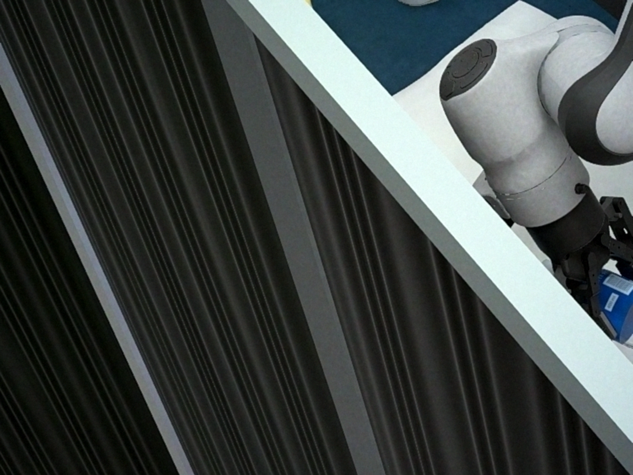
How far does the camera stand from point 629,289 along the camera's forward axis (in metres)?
2.000

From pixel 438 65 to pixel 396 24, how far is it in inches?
3.94

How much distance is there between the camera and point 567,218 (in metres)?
1.909

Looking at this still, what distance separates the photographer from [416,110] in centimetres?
242.8

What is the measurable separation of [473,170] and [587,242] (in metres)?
0.438

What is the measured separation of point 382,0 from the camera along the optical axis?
2568 millimetres

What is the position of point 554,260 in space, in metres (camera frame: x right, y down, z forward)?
(0.235, 0.022, 1.949)

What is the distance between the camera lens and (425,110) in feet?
7.957

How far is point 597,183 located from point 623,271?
0.295m

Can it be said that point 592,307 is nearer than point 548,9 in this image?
Yes

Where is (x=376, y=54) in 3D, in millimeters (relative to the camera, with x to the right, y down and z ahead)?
(76, -233, 2509)

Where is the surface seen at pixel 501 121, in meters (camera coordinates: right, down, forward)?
(0.173, -0.108, 1.836)

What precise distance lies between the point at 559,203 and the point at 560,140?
6.0 cm

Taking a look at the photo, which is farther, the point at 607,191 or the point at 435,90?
the point at 435,90

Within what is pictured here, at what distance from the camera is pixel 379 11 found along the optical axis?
8.388 feet

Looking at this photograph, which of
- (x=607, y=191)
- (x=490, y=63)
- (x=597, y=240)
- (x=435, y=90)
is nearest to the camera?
(x=490, y=63)

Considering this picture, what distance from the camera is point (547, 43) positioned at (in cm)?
184.7

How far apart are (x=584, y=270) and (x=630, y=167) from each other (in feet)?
1.251

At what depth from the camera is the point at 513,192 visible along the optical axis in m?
1.887

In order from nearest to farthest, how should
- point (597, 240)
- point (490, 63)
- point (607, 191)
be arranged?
point (490, 63), point (597, 240), point (607, 191)

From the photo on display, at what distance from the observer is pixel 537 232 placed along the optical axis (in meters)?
1.926

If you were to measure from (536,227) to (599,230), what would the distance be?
2.55 inches

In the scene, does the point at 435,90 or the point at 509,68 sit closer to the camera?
the point at 509,68
